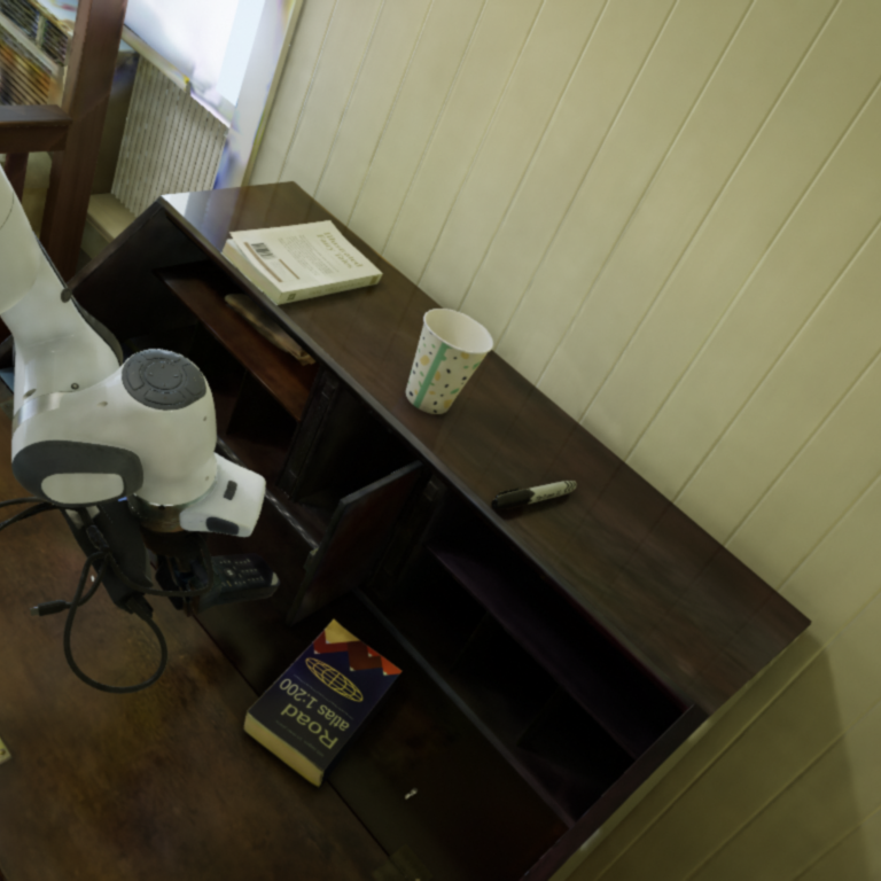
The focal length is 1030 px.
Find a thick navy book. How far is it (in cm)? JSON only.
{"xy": [335, 664], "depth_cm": 123.7}
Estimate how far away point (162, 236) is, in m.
1.520
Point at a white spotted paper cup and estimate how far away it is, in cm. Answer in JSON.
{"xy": [449, 335], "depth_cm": 130.1}
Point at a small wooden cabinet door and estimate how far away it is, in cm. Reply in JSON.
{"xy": [373, 517], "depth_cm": 124.9}
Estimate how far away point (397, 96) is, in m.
1.504
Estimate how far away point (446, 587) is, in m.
1.436
